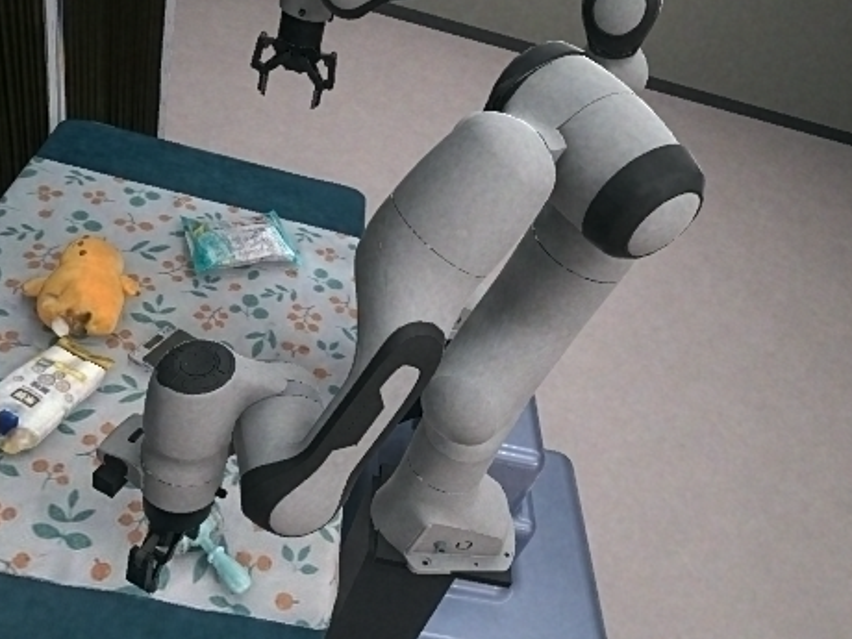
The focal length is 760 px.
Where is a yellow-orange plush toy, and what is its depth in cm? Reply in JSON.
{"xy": [97, 308], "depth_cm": 122.2}
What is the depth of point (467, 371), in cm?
82.4
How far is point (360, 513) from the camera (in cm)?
122.9
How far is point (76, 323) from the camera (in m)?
1.230
